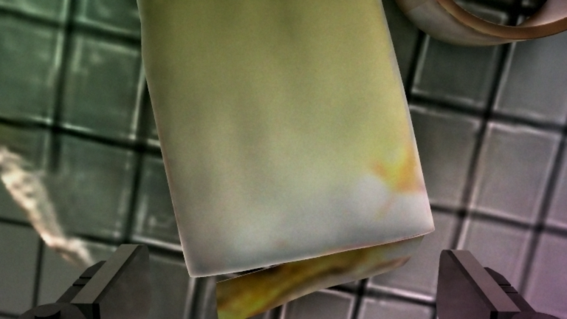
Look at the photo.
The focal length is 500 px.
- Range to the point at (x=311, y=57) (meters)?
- About 0.180m.
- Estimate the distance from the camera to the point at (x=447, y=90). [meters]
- About 0.227m.
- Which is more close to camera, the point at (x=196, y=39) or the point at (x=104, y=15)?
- The point at (x=196, y=39).
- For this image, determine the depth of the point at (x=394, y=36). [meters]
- About 0.223m.
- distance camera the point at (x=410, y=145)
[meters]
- About 0.192m.
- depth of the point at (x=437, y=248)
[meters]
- About 0.240m.
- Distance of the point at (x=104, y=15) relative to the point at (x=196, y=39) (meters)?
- About 0.068m.
